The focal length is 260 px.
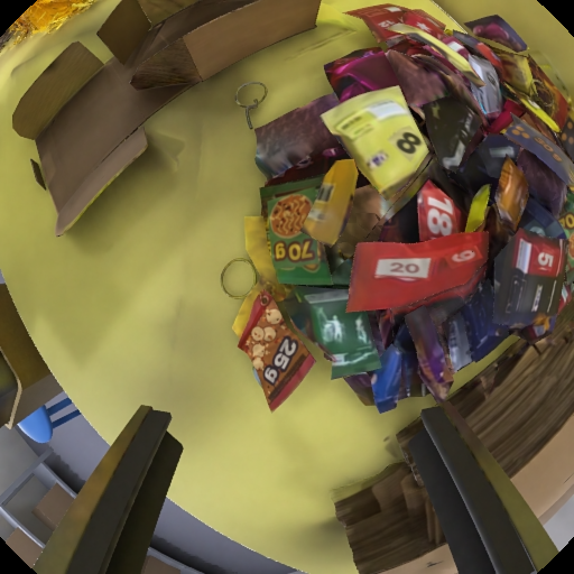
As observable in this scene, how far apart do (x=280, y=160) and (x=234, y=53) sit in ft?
0.32

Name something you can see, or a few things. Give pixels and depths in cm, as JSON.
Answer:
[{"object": "green packet", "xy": [344, 349], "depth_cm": 13.8}, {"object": "open brown cardboard box", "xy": [70, 112], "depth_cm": 14.5}, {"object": "red packet", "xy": [448, 258], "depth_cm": 10.4}]

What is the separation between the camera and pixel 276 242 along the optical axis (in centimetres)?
15.1

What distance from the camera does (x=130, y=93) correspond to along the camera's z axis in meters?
0.15

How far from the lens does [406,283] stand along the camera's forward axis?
10.4cm

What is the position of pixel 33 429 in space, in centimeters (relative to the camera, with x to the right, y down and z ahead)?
(-92.9, 52.3, 52.7)

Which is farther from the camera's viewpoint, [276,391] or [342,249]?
[276,391]

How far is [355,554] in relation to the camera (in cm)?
12.6

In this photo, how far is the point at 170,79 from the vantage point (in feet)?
0.45

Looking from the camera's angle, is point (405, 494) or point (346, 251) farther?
point (405, 494)

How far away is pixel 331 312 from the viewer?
14.2 centimetres

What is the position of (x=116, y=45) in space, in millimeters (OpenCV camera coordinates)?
(-138, -195, 113)

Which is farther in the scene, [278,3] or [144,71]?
[144,71]

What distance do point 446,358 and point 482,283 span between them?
0.06 m

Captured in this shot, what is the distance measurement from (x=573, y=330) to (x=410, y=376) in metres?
0.19

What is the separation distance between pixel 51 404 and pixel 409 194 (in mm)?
1873

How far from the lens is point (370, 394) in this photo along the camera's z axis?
6.52 inches

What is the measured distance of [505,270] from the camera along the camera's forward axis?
104 millimetres
